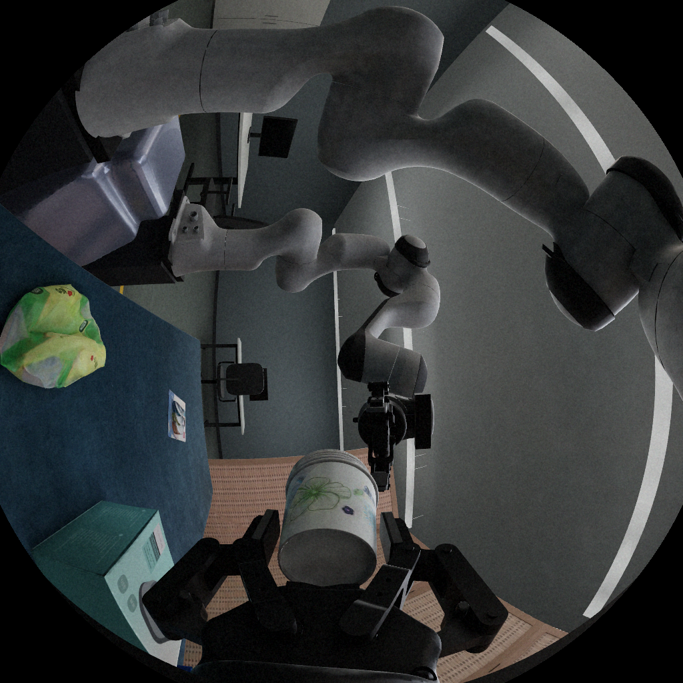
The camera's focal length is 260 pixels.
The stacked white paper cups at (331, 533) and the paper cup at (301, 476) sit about three inches from each other.
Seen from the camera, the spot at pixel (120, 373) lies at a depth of twelve inches.
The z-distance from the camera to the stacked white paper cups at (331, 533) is four inches.
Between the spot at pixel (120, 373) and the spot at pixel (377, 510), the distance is fifty-five inches.
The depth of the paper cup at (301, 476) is seven inches.
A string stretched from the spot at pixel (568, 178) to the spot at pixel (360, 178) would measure ten inches.
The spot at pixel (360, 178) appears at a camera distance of eleven inches.
